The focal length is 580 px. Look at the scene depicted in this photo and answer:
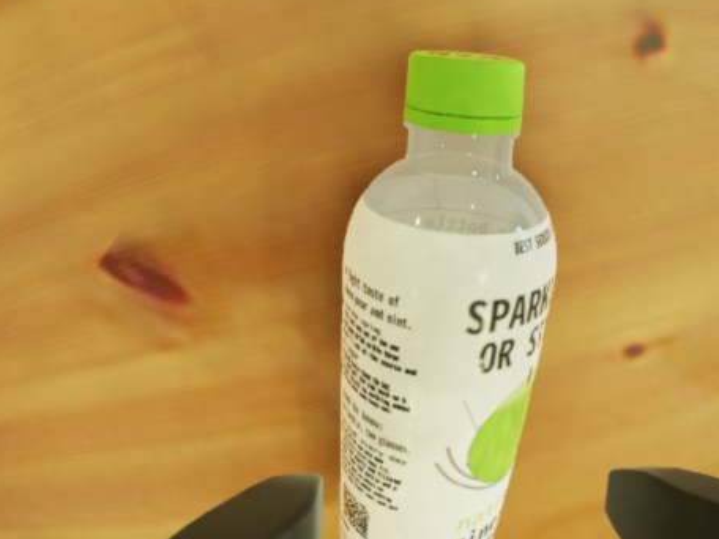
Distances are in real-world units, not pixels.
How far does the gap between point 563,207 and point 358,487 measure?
0.116m

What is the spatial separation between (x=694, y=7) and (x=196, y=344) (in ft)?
0.713

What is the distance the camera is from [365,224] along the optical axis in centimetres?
14.7

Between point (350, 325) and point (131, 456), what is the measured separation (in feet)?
0.486

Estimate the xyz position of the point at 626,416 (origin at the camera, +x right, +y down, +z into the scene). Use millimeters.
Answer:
(117, 65, 230)

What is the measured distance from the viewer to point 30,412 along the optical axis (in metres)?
0.232

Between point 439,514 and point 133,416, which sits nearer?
point 439,514

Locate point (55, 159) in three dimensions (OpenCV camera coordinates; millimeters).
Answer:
(-107, -38, 182)

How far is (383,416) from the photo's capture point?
0.158m

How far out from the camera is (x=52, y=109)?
0.571ft

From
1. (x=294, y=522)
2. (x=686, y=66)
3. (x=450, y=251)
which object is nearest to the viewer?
(x=294, y=522)

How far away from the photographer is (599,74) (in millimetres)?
169

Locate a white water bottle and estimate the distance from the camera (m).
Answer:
(413, 464), 0.160 m

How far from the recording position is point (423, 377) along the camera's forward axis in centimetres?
14.6

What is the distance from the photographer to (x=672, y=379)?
221 mm

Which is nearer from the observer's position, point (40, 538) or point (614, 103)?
point (614, 103)

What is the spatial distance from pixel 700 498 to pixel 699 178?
0.125 metres

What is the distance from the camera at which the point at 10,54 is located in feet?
0.541
